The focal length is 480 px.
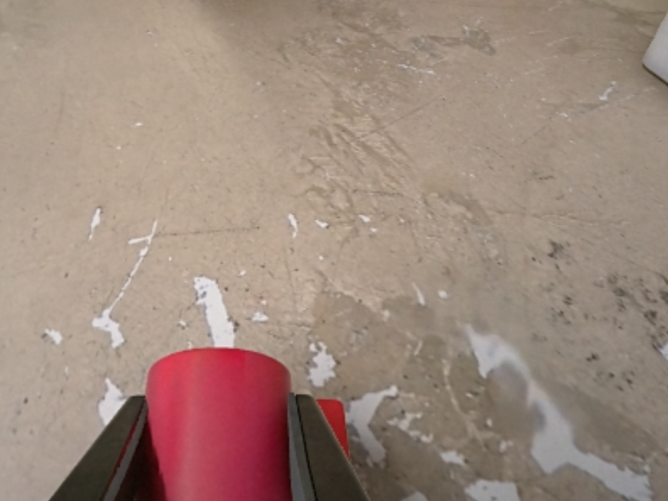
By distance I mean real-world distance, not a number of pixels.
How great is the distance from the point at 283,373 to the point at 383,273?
0.115m

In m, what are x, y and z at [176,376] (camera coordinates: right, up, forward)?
(-0.029, -0.022, 0.085)

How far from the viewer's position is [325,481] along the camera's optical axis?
7.2 centimetres

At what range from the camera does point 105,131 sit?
9.02 inches

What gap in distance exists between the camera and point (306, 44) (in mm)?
302

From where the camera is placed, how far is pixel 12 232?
185mm

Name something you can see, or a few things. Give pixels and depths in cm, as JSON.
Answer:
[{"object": "red round block", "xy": [222, 489], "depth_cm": 7.5}]

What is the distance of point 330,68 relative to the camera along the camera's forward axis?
28.9cm

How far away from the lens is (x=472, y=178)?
24.7 cm

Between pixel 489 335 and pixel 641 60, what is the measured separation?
24.7cm

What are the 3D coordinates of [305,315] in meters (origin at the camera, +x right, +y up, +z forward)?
(-0.013, -0.024, 0.187)

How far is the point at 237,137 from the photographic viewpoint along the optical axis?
240 millimetres

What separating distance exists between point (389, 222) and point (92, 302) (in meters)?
0.130

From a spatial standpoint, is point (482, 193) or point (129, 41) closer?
point (482, 193)

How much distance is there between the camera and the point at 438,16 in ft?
1.131

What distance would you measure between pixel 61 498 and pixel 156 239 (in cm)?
14.5

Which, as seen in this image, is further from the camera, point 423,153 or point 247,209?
point 423,153

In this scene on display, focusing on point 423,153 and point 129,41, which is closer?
point 423,153
